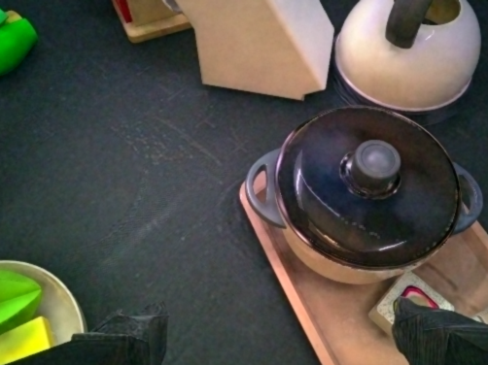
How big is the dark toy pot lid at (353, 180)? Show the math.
Physical span ≈ 11.4 cm
Edges: (282, 145), (452, 230)
Span in the image = √((452 - 282)² + (230 - 145)²) = 190 px
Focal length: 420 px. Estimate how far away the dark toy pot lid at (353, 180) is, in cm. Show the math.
Depth = focal length × physical span / span in the image = 420 × 11.4 / 190 = 25.2 cm
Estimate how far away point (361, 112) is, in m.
0.28
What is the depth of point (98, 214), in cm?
31.7
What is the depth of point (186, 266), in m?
0.30
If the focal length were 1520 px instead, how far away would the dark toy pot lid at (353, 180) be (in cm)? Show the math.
Depth = focal length × physical span / span in the image = 1520 × 11.4 / 190 = 91.2 cm
